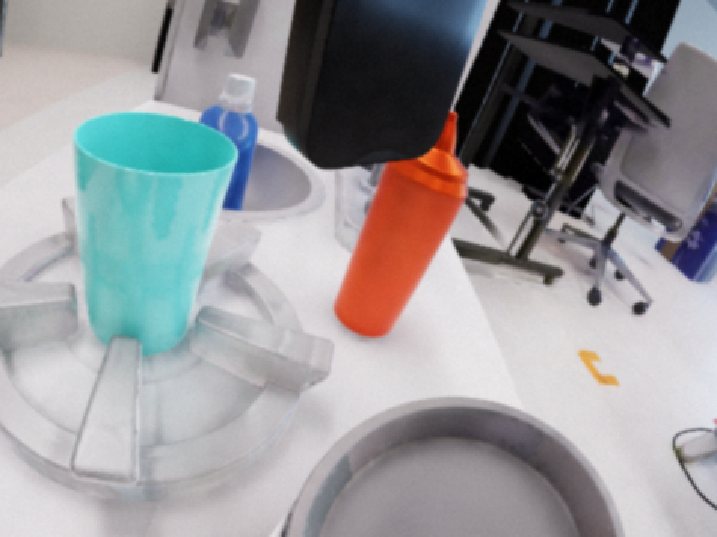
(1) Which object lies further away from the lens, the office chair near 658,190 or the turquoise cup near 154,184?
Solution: The office chair.
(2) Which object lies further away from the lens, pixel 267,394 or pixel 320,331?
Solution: Pixel 320,331.
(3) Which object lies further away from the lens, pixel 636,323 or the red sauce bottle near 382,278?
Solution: Pixel 636,323.
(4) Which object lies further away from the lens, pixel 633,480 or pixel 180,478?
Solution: Pixel 633,480.
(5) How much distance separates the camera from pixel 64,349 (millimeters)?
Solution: 116 millimetres.
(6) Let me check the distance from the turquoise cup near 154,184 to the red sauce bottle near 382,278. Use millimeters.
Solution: 107 millimetres.
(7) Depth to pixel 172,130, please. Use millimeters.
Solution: 124 millimetres.
